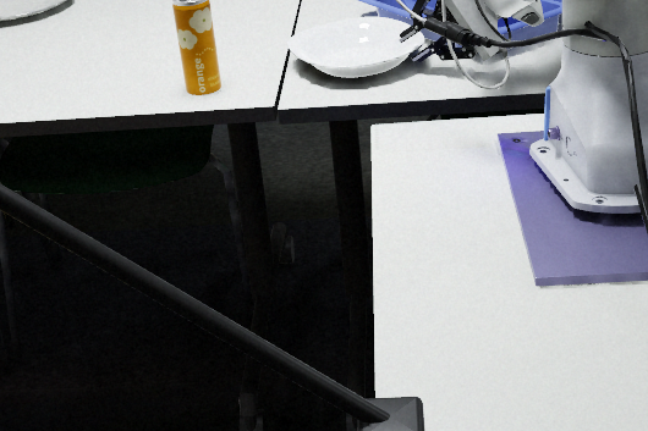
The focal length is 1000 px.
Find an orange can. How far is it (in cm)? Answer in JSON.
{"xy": [199, 33], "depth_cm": 153.6}
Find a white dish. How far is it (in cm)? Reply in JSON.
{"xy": [382, 51], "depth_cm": 167.5}
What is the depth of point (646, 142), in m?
1.073
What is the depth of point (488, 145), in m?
1.292
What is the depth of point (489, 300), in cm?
98.8
